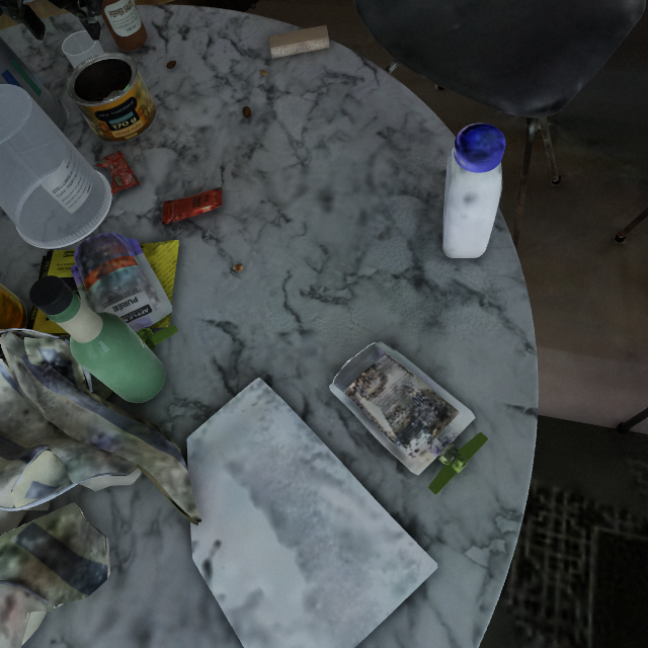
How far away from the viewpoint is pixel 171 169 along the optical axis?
65.3 cm

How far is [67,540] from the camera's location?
0.45 metres

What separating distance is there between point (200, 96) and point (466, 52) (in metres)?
0.64

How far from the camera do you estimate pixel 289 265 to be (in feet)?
1.88

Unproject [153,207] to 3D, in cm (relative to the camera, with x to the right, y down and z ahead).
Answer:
(-19.4, -13.3, 63.1)

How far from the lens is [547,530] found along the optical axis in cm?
110.6

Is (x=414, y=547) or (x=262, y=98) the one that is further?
(x=262, y=98)

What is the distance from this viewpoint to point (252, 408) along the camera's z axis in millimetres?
497

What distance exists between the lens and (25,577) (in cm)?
43.3

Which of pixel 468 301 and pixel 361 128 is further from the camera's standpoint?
pixel 361 128

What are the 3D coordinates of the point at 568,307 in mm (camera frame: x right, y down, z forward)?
(582, -40, 1317)

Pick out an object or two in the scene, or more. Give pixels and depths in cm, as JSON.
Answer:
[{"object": "blue capped white bottle", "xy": [464, 217], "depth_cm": 47.7}, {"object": "white paper sheet", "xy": [260, 491], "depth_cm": 46.2}, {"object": "pouch", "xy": [377, 392], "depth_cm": 48.0}]

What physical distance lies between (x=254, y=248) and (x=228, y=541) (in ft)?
0.96

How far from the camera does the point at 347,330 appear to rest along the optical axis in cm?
53.3

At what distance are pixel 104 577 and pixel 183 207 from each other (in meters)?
0.38

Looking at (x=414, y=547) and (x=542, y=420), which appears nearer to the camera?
(x=414, y=547)

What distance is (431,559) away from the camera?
1.394 ft

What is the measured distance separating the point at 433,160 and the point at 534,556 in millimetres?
847
